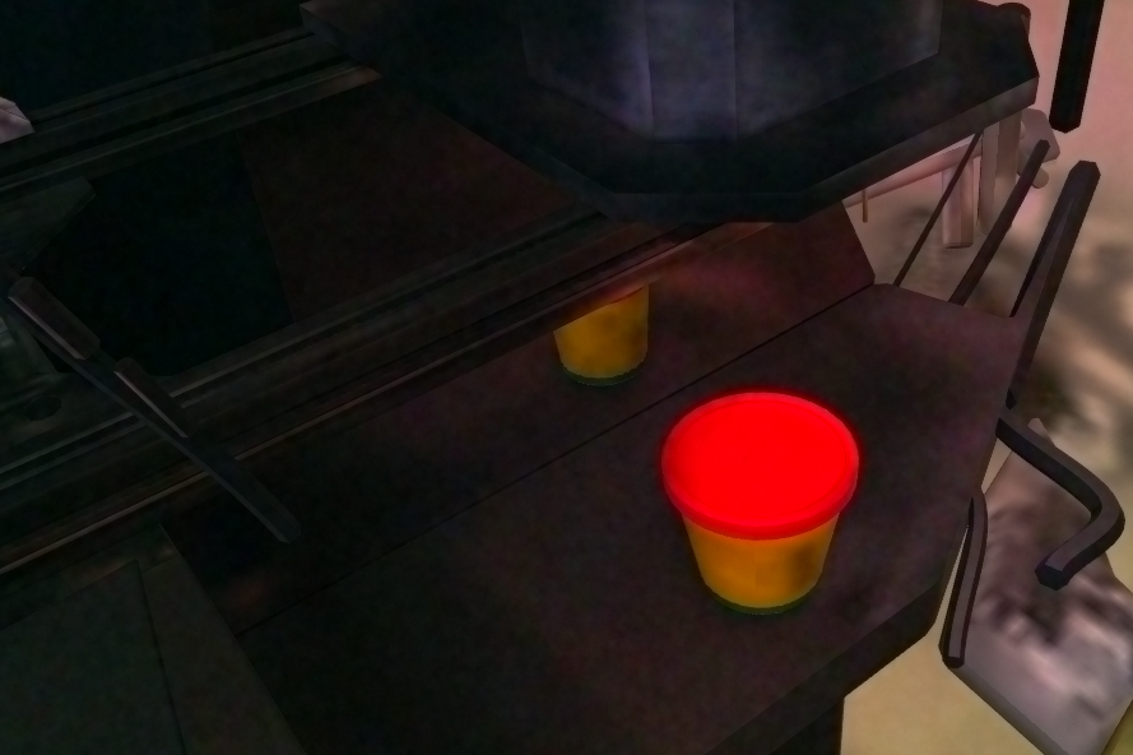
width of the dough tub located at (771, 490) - 6.5 centimeters.
